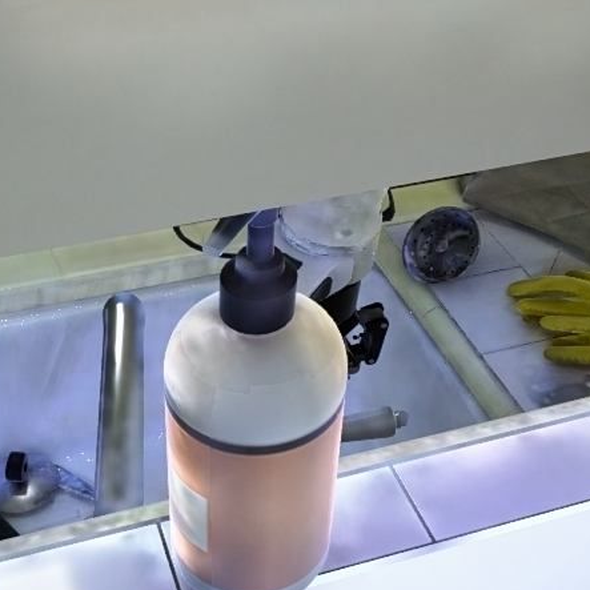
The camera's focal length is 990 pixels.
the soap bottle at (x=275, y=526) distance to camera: 0.37 metres
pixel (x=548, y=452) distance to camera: 0.48 metres
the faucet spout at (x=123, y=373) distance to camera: 0.62 metres
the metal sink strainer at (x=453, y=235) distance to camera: 1.03 metres
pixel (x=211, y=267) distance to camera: 1.04 metres
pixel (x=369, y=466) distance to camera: 0.46 metres
